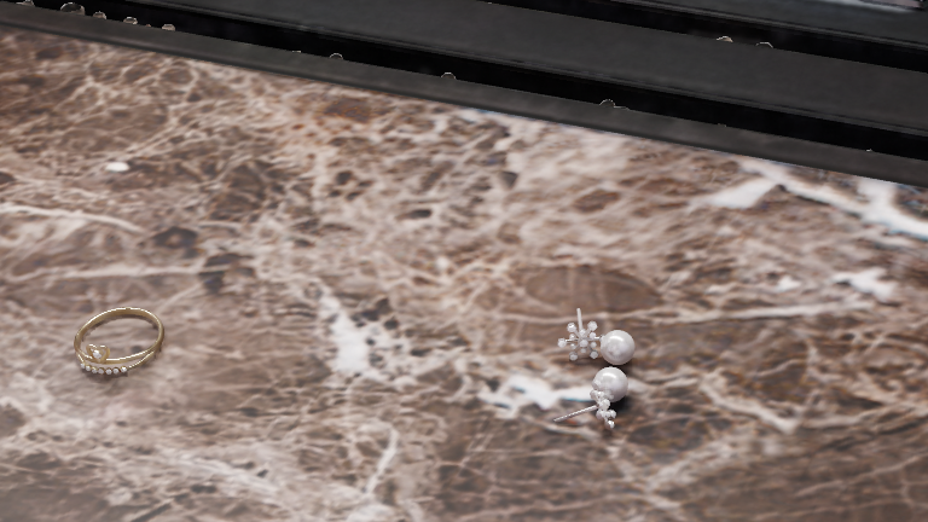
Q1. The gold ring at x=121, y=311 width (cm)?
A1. 2.0 centimeters

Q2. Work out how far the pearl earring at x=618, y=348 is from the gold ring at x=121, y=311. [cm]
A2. 11.2 centimeters

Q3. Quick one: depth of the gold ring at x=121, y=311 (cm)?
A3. 69.0 centimeters

